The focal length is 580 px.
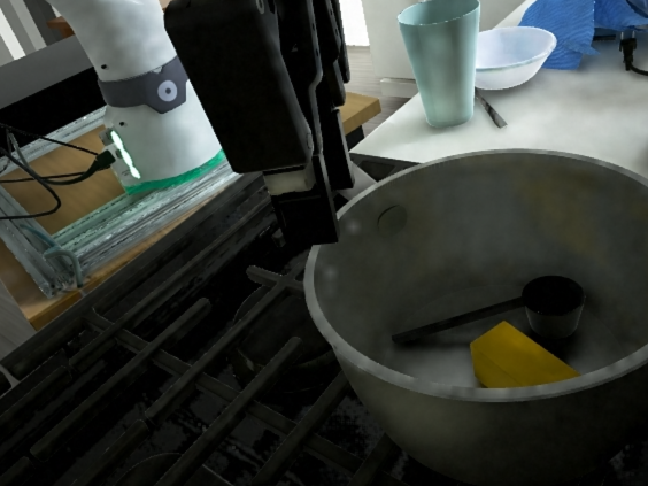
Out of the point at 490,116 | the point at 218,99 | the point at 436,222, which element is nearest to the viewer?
the point at 218,99

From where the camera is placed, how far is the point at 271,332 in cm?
47.2

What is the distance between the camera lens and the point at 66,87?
3.843 ft

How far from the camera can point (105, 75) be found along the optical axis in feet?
2.407

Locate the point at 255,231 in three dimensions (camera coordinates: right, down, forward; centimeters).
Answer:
(-7.2, -1.2, 60.8)

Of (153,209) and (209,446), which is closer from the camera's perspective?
(209,446)

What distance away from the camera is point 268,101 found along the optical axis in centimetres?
17.5

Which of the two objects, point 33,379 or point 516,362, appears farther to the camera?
point 33,379

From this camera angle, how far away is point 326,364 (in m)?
0.452

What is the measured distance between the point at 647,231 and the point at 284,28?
229 mm

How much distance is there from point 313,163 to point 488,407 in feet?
0.390

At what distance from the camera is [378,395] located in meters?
0.265

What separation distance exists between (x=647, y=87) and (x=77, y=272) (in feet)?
2.302

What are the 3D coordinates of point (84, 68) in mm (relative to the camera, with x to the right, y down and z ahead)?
(-498, -363, 1199)

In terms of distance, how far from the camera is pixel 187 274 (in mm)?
512

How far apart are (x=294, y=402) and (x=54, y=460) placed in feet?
0.633

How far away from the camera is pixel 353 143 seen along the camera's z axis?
0.947 m
